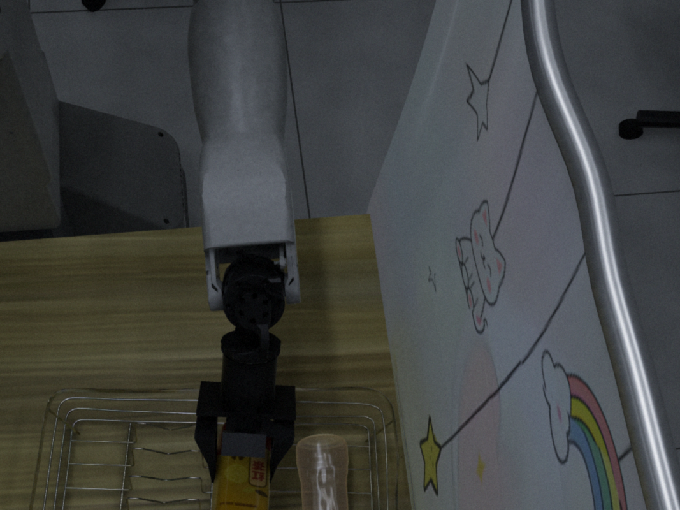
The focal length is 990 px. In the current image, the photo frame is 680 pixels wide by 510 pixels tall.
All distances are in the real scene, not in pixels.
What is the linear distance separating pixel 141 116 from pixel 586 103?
1.07 meters

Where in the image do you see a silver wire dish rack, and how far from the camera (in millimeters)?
[105,391], 1145 millimeters

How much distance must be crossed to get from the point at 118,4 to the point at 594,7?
1.20m

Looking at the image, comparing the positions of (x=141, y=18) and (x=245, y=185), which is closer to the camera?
(x=245, y=185)

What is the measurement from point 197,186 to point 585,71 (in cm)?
100.7

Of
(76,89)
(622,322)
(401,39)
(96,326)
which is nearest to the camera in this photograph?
(622,322)

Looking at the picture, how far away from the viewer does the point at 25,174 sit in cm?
119.3

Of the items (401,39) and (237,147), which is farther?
(401,39)

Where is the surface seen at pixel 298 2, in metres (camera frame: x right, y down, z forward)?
(-0.103, -0.625, 2.444)

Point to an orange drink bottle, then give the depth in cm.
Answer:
(314, 454), 115.1 cm

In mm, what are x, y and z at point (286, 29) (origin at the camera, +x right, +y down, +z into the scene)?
(-131, -552, 2408)

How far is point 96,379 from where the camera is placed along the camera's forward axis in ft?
4.10

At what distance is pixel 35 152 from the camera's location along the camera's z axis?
1.15 m

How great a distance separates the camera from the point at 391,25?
96.21 inches

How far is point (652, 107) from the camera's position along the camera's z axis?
2418 mm

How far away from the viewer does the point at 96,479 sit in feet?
3.94

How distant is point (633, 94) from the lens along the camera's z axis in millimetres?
2430

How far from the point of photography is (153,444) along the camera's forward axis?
1224 millimetres

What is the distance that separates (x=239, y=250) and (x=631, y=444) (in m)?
0.57
